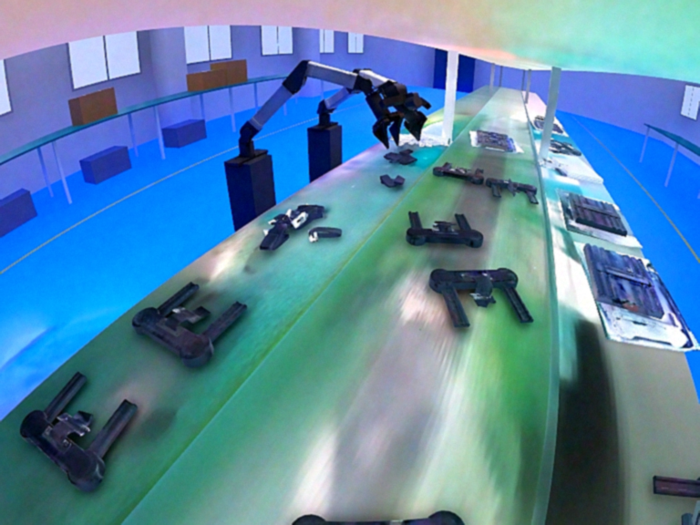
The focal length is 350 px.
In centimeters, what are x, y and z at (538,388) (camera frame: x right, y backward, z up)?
(26.9, -43.5, -18.1)

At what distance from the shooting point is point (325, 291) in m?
0.628

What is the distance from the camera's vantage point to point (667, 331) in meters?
0.496

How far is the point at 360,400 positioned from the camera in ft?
1.429

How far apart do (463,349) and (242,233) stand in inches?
21.92

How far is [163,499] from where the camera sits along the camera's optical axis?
29.9 centimetres

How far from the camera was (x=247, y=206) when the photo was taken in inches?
54.27

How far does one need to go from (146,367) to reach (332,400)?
0.290 m

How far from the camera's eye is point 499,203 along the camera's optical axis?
97.0 centimetres

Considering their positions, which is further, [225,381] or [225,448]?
[225,381]

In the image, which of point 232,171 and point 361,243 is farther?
point 232,171

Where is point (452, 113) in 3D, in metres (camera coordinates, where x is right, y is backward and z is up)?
(0.457, -1.436, 0.664)

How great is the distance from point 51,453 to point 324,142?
1762mm

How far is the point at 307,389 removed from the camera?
449 millimetres

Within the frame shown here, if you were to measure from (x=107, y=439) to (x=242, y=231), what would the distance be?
56.6 centimetres

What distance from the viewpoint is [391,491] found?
1.078ft

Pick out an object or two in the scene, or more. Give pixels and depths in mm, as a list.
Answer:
- white sheet (614, 330): 515 mm
- black bracket assembly (442, 232): 765 mm
